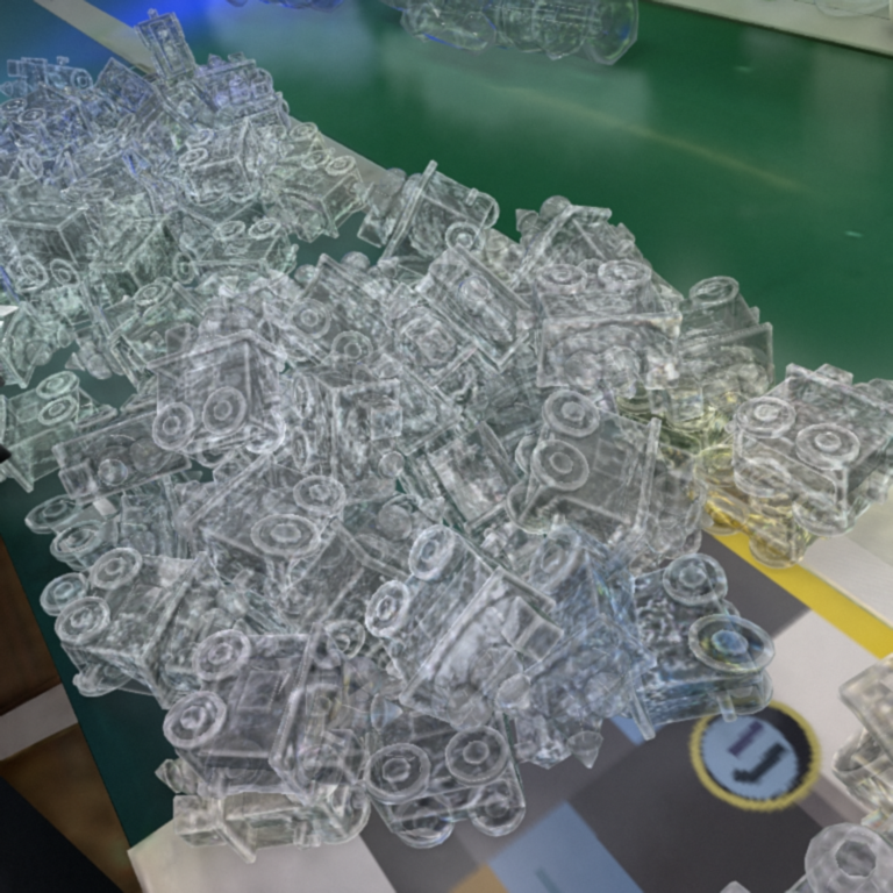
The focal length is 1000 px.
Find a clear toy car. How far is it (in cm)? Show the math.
Pixel: (257, 530)
Edge pixels: (214, 567), (285, 467)
Span in pixels = sqrt((285 - 214)^2 + (567 - 467)^2) = 123 px
Physical span ≈ 5.1 cm
Depth = focal length * physical span / span in pixels = 1000 * 5.1 / 123 = 41.5 cm
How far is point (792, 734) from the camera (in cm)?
34.8
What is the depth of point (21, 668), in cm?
112.1
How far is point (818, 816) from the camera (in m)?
0.325
